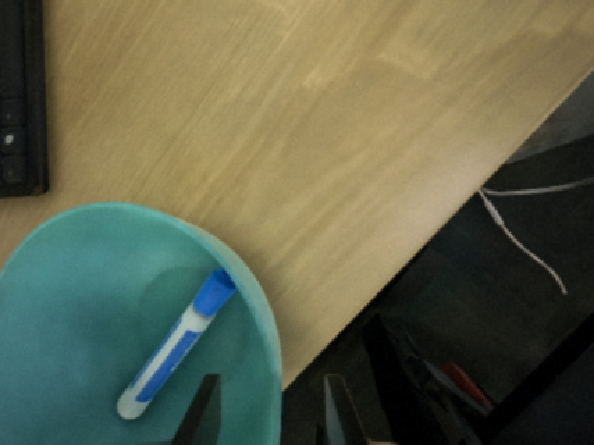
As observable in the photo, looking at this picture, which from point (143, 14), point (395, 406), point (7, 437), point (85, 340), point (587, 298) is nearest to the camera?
point (7, 437)

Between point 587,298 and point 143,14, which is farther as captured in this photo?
point 587,298

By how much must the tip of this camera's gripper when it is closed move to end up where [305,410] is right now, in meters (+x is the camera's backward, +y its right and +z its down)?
(-0.811, 0.035, 0.630)

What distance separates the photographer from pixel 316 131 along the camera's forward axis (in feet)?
0.535

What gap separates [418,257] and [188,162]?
766 mm

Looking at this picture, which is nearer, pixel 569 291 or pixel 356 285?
pixel 356 285

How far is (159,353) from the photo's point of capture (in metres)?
0.146

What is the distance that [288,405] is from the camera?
3.009 ft

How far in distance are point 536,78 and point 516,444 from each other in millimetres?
245

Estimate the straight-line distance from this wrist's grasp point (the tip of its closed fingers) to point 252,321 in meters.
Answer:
0.067

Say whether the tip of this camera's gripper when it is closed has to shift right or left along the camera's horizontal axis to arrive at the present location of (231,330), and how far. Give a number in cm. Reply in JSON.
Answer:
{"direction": "left", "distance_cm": 3.7}

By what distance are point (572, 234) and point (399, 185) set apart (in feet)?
3.245

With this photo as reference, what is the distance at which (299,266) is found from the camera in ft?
0.537

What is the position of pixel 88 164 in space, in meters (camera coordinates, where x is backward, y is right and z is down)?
(-0.192, -0.176, -0.049)

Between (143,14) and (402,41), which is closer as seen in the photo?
(402,41)

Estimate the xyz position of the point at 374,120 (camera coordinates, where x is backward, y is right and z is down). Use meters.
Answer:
(-0.157, 0.048, -0.065)

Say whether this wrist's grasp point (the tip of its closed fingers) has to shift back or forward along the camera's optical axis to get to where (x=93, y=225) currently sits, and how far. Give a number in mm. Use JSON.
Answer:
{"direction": "forward", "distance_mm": 35}

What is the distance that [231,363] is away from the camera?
16.7cm

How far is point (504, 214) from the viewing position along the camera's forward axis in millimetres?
817

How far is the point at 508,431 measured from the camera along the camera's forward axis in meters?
0.188

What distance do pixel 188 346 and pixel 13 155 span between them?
0.722 ft

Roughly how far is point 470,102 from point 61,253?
0.258m

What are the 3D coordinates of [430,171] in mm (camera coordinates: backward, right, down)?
(-152, 79, -30)

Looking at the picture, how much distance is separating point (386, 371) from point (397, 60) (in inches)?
22.66

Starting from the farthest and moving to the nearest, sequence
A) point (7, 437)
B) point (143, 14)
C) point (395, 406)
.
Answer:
point (395, 406) > point (143, 14) > point (7, 437)

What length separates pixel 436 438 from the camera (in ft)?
1.129

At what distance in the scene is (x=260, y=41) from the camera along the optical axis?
17.0 cm
